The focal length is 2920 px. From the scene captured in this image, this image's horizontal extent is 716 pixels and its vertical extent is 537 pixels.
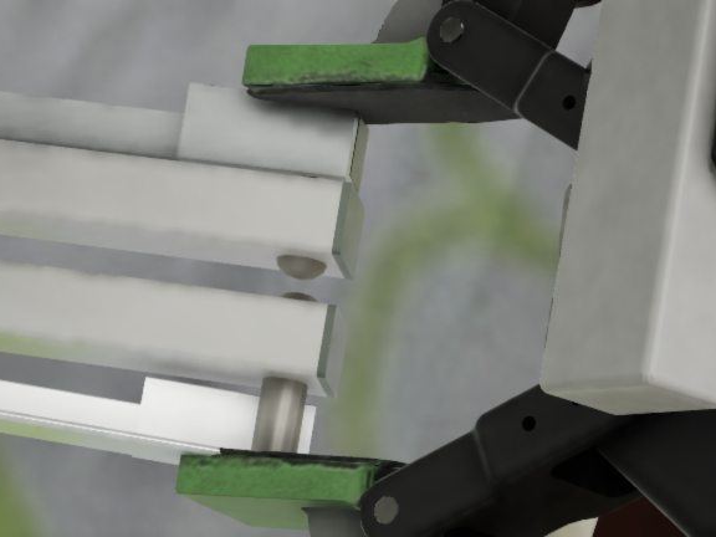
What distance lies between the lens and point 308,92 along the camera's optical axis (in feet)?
1.640

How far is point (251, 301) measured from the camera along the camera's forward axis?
501mm

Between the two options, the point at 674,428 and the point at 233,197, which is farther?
the point at 233,197

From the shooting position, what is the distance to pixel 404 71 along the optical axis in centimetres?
48.8

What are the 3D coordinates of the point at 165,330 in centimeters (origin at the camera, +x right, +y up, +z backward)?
(-3.3, -1.1, -50.1)

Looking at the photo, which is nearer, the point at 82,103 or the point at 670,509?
the point at 670,509

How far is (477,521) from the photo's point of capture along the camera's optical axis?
465 mm

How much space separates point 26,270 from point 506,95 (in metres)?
0.092

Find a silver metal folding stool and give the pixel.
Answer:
[260, 168]

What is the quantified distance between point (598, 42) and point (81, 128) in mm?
175

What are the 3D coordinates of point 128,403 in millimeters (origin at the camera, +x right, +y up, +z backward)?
(-40, -23, -505)

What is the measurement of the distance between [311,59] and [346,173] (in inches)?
0.83

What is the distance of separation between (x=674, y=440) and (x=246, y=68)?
4.34 inches

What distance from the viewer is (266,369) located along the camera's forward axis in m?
0.499

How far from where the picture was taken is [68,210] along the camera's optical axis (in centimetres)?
50.4

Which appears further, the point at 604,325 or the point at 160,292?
the point at 160,292

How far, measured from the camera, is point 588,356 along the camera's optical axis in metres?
0.344

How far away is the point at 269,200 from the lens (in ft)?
1.642
